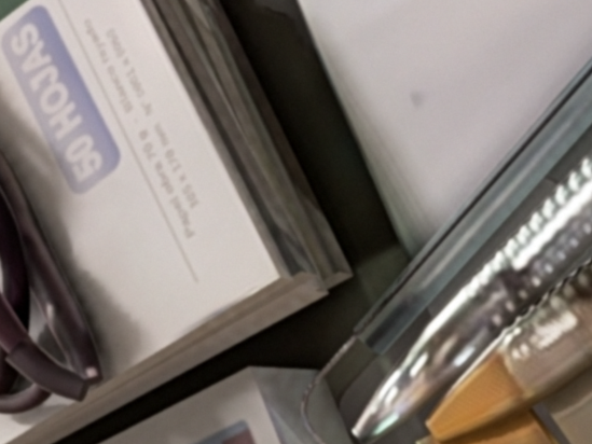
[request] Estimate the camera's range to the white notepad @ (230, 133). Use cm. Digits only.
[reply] 28.6
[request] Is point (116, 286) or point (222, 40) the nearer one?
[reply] point (116, 286)
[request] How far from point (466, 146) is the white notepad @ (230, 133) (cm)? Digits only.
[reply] 6.2
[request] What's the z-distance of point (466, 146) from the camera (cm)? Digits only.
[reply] 29.1
